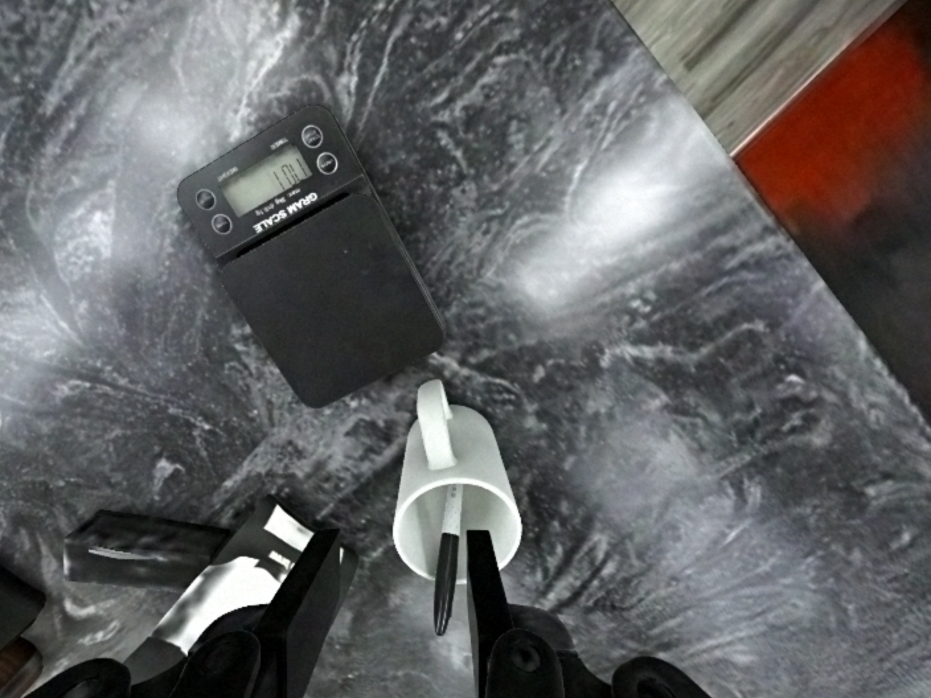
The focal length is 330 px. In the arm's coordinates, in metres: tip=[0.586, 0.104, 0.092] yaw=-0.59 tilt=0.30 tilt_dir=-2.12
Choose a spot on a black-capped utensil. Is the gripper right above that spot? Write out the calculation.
Black-capped utensil: pixel (441, 619)
Spot straight below the gripper: (424, 354)
Error right in the image ≈ 0.012 m
Error up in the image ≈ -0.123 m
Image right, in the arm's axes = (cos(yaw), sin(yaw)) = (cos(-0.59), sin(-0.59)) = (0.831, -0.556)
Image up, in the arm's axes = (-sin(yaw), cos(yaw)) = (0.556, 0.831)
Move = error right * image right + error up * image up = 0.012 * (0.831, -0.556) + (-0.123) * (0.556, 0.831) = (-0.058, -0.109) m
New position = tip + move = (0.586, 0.104) + (-0.058, -0.109) = (0.528, -0.005) m
Length of the move = sqrt((-0.058)^2 + (-0.109)^2) = 0.123 m
Lined up (within 0.02 m)? 0.123 >= 0.02, so no
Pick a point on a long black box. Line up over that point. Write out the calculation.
Long black box: pixel (91, 553)
Spot straight below the gripper: (424, 354)
Error right in the image ≈ -0.290 m
Error up in the image ≈ -0.170 m
Image right, in the arm's axes = (cos(yaw), sin(yaw)) = (cos(-0.59), sin(-0.59)) = (0.831, -0.556)
Image up, in the arm's axes = (-sin(yaw), cos(yaw)) = (0.556, 0.831)
Move = error right * image right + error up * image up = -0.290 * (0.831, -0.556) + (-0.170) * (0.556, 0.831) = (-0.336, 0.020) m
New position = tip + move = (0.586, 0.104) + (-0.336, 0.020) = (0.250, 0.124) m
Length of the move = sqrt((-0.336)^2 + 0.020^2) = 0.337 m
Lined up to begin with (within 0.02 m)? 0.337 >= 0.02, so no
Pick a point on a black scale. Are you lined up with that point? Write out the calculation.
Black scale: pixel (270, 232)
Spot straight below the gripper: (424, 354)
Error right in the image ≈ -0.111 m
Error up in the image ≈ 0.101 m
Image right, in the arm's axes = (cos(yaw), sin(yaw)) = (cos(-0.59), sin(-0.59)) = (0.831, -0.556)
Image up, in the arm's axes = (-sin(yaw), cos(yaw)) = (0.556, 0.831)
Move = error right * image right + error up * image up = -0.111 * (0.831, -0.556) + 0.101 * (0.556, 0.831) = (-0.036, 0.146) m
New position = tip + move = (0.586, 0.104) + (-0.036, 0.146) = (0.550, 0.250) m
Length of the move = sqrt((-0.036)^2 + 0.146^2) = 0.150 m
Lined up (within 0.02 m)? 0.150 >= 0.02, so no
